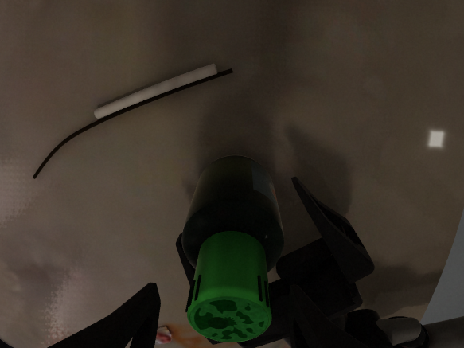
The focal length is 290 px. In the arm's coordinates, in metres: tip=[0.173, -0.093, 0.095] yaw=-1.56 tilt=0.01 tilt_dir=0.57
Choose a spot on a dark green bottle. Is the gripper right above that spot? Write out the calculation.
Dark green bottle: at (223, 186)
Where the gripper would land: (224, 268)
Offset right in the image ≈ -0.003 m
Offset up in the image ≈ 0.024 m
Image right, in the arm's axes = (cos(yaw), sin(yaw)) = (cos(-1.56), sin(-1.56)) = (0.011, -1.000)
Image up, in the arm's axes = (-sin(yaw), cos(yaw)) = (1.000, 0.011)
Move = offset right × image right + offset up × image up = -0.003 × (0.011, -1.000) + 0.024 × (1.000, 0.011) = (0.024, 0.003) m
Target = tip + move = (0.173, -0.093) + (0.024, 0.003) = (0.197, -0.090) m
Distance to move = √(0.024² + 0.003²) = 0.024 m
Lined up (within 0.02 m)? 0.024 ≥ 0.02, so no
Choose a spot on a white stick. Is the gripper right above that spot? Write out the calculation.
White stick: at (126, 103)
Where the gripper would land: (224, 268)
Offset right in the image ≈ -0.079 m
Offset up in the image ≈ 0.067 m
Image right, in the arm's axes = (cos(yaw), sin(yaw)) = (cos(-1.56), sin(-1.56)) = (0.011, -1.000)
Image up, in the arm's axes = (-sin(yaw), cos(yaw)) = (1.000, 0.011)
Move = offset right × image right + offset up × image up = -0.079 × (0.011, -1.000) + 0.067 × (1.000, 0.011) = (0.066, 0.080) m
Target = tip + move = (0.173, -0.093) + (0.066, 0.080) = (0.239, -0.013) m
Distance to move = √(0.066² + 0.080²) = 0.104 m
Lined up (within 0.02 m)? 0.104 ≥ 0.02, so no
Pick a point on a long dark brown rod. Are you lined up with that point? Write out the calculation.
Long dark brown rod: at (104, 119)
Where the gripper would land: (224, 268)
Offset right in the image ≈ -0.103 m
Offset up in the image ≈ 0.053 m
Image right, in the arm's axes = (cos(yaw), sin(yaw)) = (cos(-1.56), sin(-1.56)) = (0.011, -1.000)
Image up, in the arm's axes = (-sin(yaw), cos(yaw)) = (1.000, 0.011)
Move = offset right × image right + offset up × image up = -0.103 × (0.011, -1.000) + 0.053 × (1.000, 0.011) = (0.052, 0.104) m
Target = tip + move = (0.173, -0.093) + (0.052, 0.104) = (0.225, 0.011) m
Distance to move = √(0.052² + 0.104²) = 0.116 m
Lined up (within 0.02 m)? 0.116 ≥ 0.02, so no
